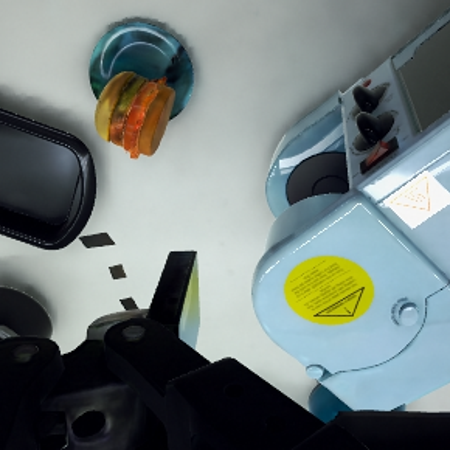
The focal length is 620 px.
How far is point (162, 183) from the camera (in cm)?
66.9
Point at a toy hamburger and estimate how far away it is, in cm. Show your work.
Position in the image: (135, 104)
Opposite edges: (121, 147), (144, 77)
Size in pixels = sqrt((144 - 121)^2 + (147 - 77)^2) = 74 px
Actual size ≈ 6.8 cm
Distance from the camera = focal length * actual size / size in pixels = 620 * 6.8 / 74 = 57.0 cm
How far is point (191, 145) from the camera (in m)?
0.642
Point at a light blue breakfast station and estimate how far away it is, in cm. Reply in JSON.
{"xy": [390, 213], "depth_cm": 42.1}
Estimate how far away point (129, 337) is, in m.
0.111
